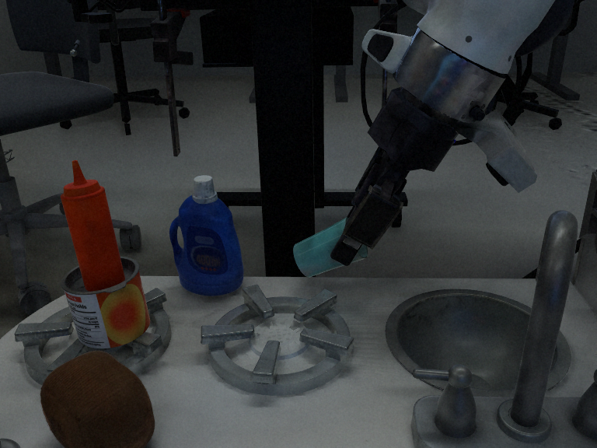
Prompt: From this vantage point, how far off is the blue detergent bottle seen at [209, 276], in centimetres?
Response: About 59.1 centimetres

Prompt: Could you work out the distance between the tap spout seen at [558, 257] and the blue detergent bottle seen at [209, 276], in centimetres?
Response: About 35.0 centimetres

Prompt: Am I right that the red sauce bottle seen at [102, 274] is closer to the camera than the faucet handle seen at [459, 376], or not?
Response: No

